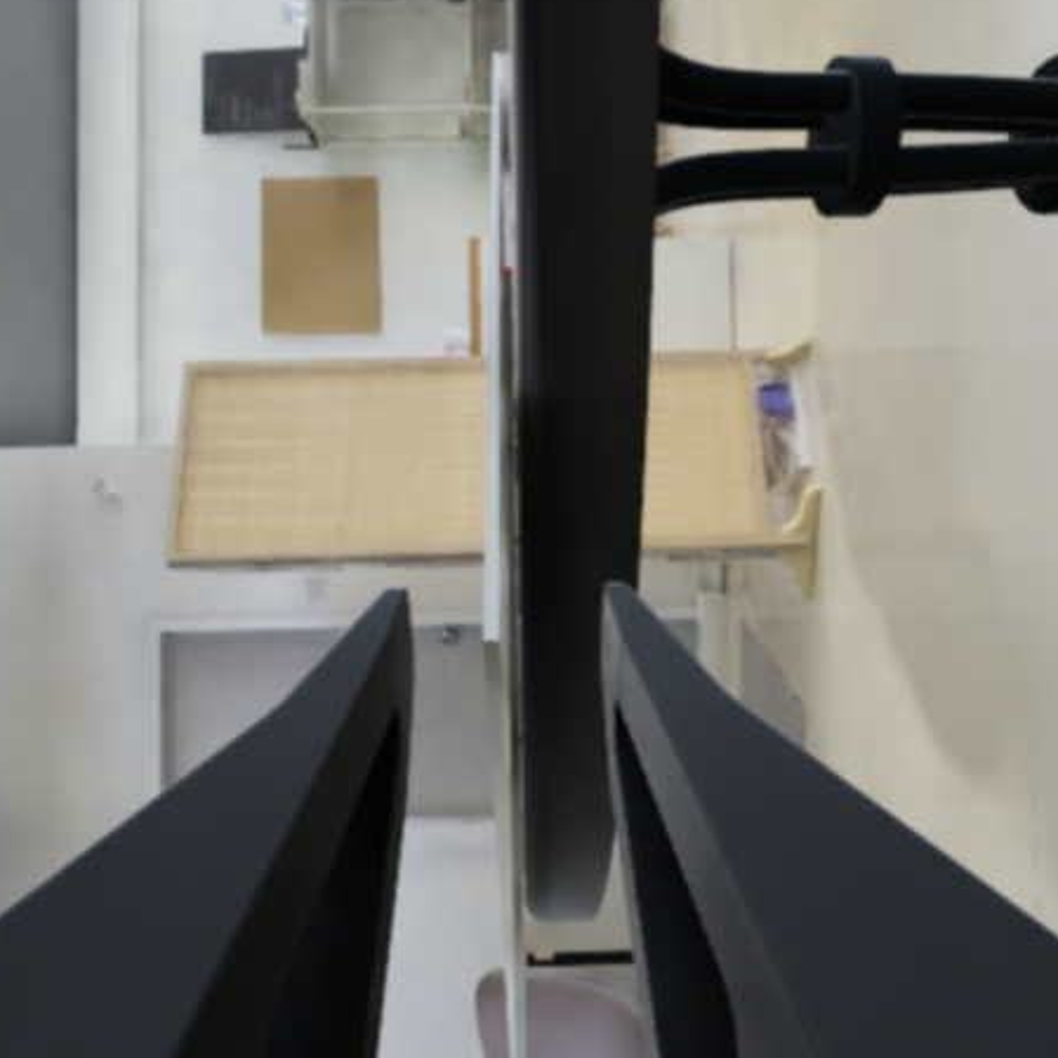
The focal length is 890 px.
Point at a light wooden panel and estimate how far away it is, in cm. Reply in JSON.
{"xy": [477, 550], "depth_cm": 208.5}
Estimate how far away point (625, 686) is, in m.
0.094
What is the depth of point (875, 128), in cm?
42.9
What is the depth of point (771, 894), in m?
0.054
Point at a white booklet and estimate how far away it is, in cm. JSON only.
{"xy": [493, 644], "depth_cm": 11.0}
